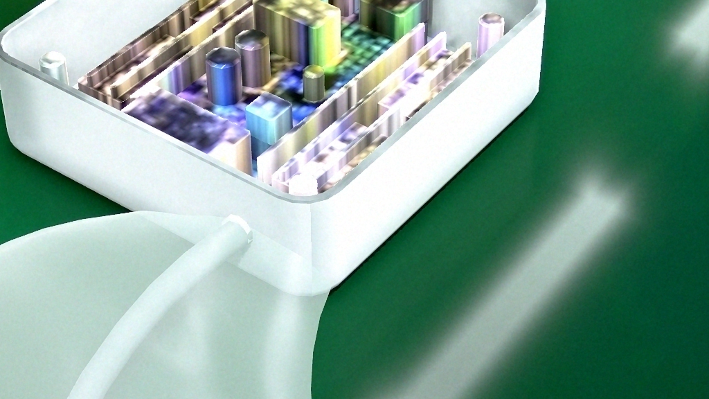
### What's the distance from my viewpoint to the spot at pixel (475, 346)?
Around 35 cm.

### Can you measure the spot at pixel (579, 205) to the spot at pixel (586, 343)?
Around 4 cm.

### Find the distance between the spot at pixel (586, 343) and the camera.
Around 35 cm.

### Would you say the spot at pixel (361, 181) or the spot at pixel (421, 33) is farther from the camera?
The spot at pixel (421, 33).

